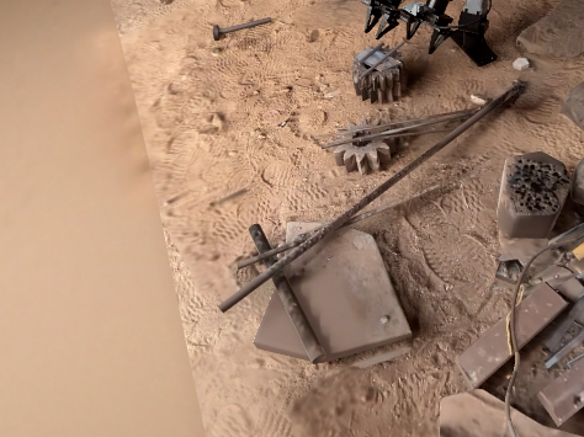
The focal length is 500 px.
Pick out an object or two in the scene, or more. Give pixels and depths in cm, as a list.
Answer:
- long thin metal rod (490, 106): 149.3 cm
- pitted hexagonal block (527, 208): 115.2 cm

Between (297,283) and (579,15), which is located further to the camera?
(579,15)

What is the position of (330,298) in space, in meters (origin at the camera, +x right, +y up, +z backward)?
(0.097, -0.196, -1.218)

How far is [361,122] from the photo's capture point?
5.078 feet

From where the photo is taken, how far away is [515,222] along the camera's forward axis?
3.827 ft

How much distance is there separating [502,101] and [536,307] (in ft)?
2.31

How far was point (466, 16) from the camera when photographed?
1.58 meters

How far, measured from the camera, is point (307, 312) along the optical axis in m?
1.21

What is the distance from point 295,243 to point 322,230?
0.252 feet

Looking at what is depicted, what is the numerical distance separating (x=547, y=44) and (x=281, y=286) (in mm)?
1171

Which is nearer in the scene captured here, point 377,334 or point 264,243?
point 377,334

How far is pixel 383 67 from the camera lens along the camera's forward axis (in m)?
1.59

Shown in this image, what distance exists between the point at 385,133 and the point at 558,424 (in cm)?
87.0

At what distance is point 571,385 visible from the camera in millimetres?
932

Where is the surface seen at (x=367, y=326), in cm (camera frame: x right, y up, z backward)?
(17.8, -25.2, -115.7)

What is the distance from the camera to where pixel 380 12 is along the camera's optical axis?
1.58m

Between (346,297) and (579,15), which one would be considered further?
(579,15)

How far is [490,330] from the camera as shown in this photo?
1.07 meters
